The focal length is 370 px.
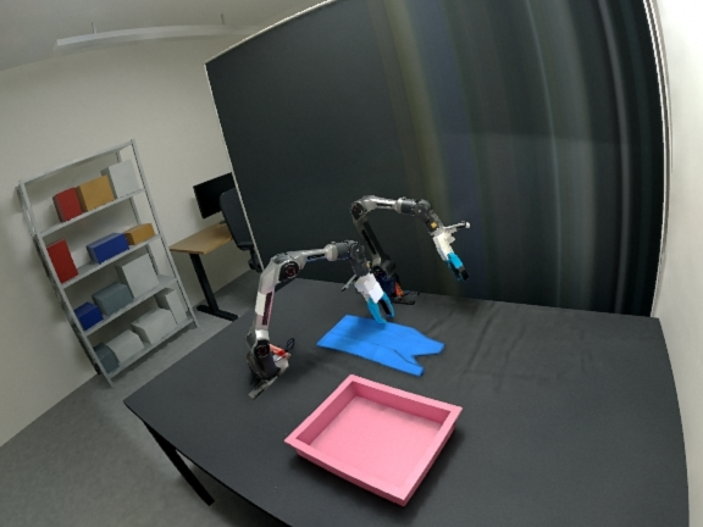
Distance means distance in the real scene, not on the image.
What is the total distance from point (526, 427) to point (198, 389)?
1.096 metres

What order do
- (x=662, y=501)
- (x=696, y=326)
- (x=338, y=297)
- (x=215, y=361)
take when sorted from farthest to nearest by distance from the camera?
(x=338, y=297) > (x=215, y=361) > (x=696, y=326) > (x=662, y=501)

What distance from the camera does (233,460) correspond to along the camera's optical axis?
35.29 inches

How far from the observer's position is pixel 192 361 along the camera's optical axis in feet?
4.605

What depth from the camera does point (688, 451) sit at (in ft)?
1.749

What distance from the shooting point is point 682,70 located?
2.078 feet

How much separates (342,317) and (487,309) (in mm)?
590

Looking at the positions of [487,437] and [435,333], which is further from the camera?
[435,333]

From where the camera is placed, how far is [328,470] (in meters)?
0.825

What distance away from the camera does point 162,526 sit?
1326 mm

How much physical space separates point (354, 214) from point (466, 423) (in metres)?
0.888

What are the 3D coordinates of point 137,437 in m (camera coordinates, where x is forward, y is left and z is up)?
(1.945, 1.400, -1.133)

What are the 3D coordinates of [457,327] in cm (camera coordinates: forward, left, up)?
(129.2, -38.4, -23.2)

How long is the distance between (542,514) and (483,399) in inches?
15.49

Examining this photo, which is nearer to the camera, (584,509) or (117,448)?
(584,509)

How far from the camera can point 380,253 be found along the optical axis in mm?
1513

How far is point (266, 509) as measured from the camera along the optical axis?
737mm
